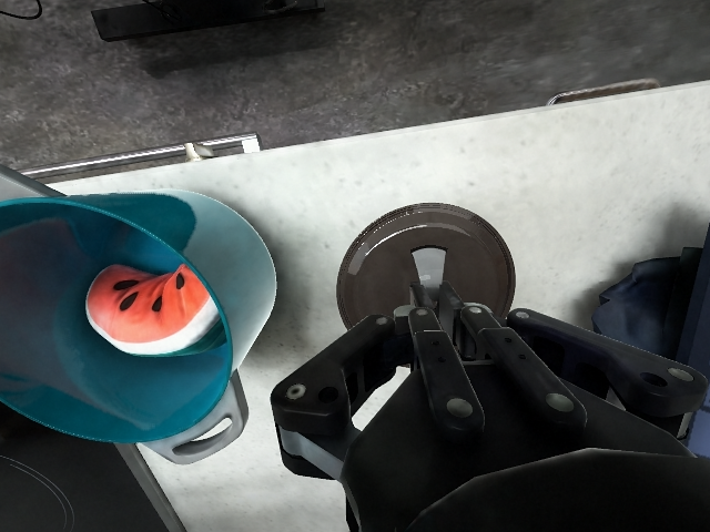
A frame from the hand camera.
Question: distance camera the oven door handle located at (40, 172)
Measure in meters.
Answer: Around 0.478 meters.

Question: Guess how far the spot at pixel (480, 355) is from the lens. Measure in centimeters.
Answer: The depth is 10.3 centimeters.

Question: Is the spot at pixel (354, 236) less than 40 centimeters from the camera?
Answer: yes

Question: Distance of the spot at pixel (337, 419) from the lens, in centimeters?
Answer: 7.9 centimeters or so.

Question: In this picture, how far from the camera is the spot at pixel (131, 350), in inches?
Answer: Maybe 6.3 inches.

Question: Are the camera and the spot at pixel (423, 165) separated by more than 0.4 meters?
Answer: no

